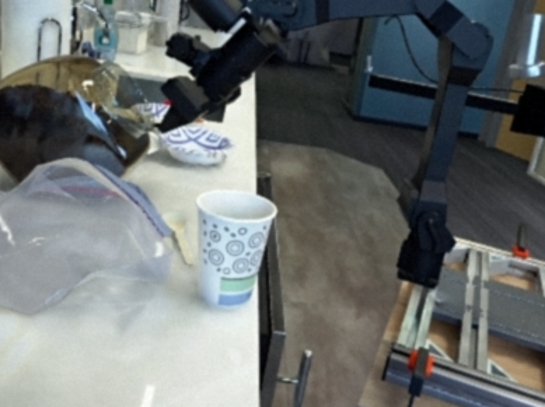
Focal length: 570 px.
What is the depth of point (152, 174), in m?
1.003
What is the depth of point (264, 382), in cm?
72.2
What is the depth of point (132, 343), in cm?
54.4
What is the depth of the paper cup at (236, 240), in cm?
64.2
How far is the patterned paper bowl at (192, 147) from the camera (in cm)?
112.3
